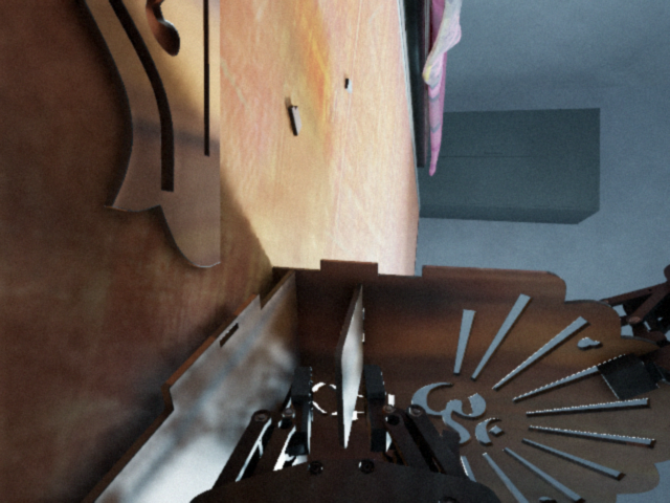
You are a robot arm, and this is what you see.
Distance of the spot at (65, 291) relative to the quilt @ (436, 60)?
Options: 90.0cm | 188.1cm
Answer: 90.0cm
Tell me the distance from the viewpoint to the quilt @ (436, 60).
Options: 82.3cm | 58.5cm
Answer: 82.3cm
Do you think the spot at (438, 502) or the loose carved side panel @ (186, 139) is closer to the camera?
Options: the loose carved side panel @ (186, 139) | the spot at (438, 502)
Answer: the spot at (438, 502)
